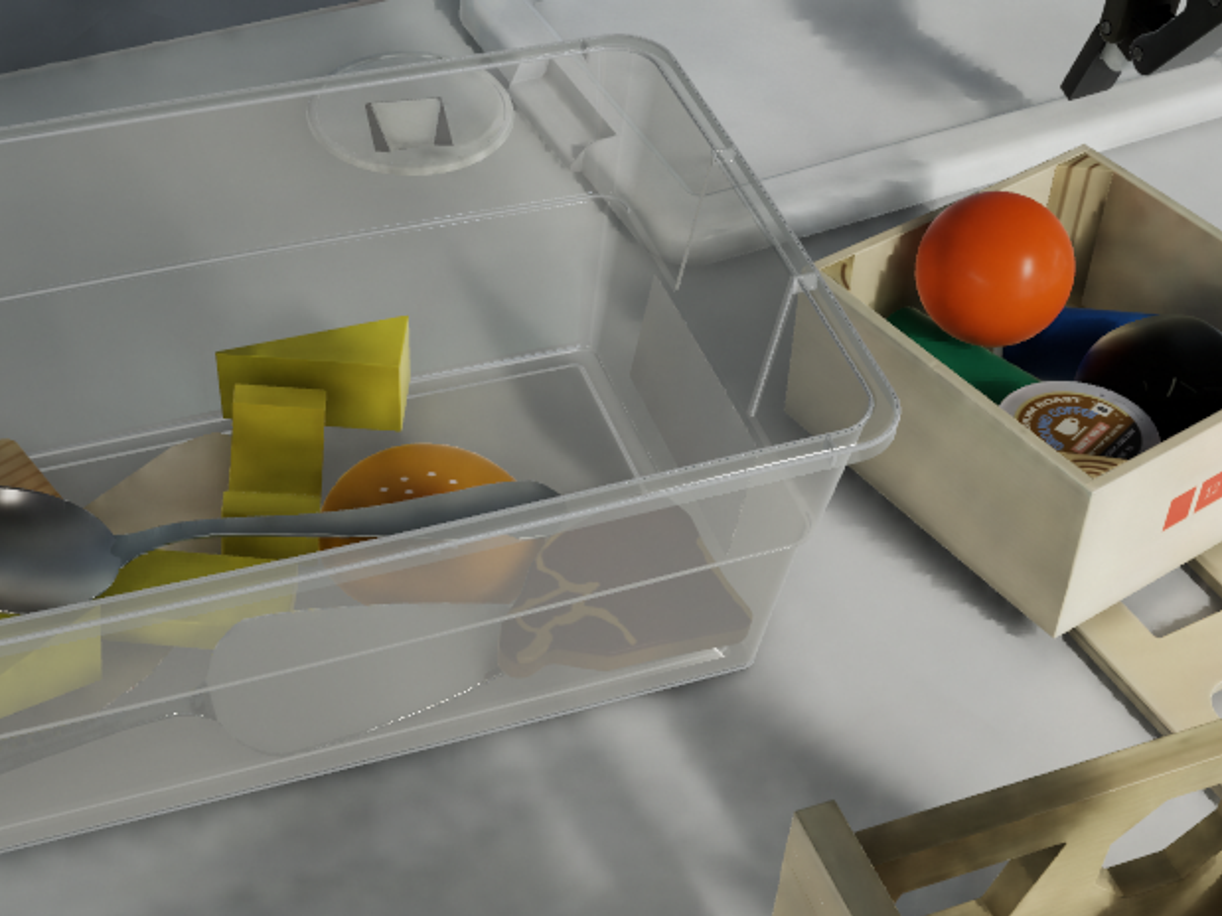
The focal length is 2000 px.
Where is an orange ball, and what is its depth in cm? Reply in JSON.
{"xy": [993, 259], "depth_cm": 64.1}
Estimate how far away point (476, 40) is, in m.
0.839
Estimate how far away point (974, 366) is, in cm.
66.7
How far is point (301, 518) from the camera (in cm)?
60.0
